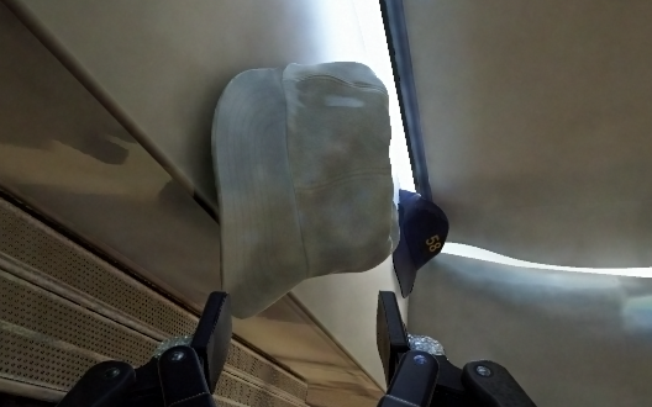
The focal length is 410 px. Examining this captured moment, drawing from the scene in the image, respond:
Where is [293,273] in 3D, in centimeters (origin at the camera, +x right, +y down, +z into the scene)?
(-2.3, 4.8, 28.5)

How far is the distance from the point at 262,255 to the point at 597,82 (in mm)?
583

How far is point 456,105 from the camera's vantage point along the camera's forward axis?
0.662m

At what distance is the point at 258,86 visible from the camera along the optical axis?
0.868 feet

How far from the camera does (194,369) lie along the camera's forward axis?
4.91 inches

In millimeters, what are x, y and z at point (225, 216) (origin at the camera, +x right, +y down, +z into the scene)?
(-52, 7, 210)

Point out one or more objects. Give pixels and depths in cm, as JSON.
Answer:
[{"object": "light grey cap", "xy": [284, 185], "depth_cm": 26.2}, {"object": "dark blue cap", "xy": [417, 223], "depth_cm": 85.5}]

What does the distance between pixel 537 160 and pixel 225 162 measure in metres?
0.683

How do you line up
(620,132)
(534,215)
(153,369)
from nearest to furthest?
(153,369) → (620,132) → (534,215)

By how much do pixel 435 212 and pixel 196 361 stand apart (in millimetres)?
773

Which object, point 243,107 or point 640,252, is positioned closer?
point 243,107

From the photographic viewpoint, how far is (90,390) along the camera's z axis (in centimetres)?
11.6

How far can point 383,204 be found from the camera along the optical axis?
0.302 metres

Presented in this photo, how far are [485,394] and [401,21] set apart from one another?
524 millimetres

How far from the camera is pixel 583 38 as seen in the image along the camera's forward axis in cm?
54.4

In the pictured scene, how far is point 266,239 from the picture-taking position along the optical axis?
24.7cm

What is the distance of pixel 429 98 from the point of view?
2.154 ft

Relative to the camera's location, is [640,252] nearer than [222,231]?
No
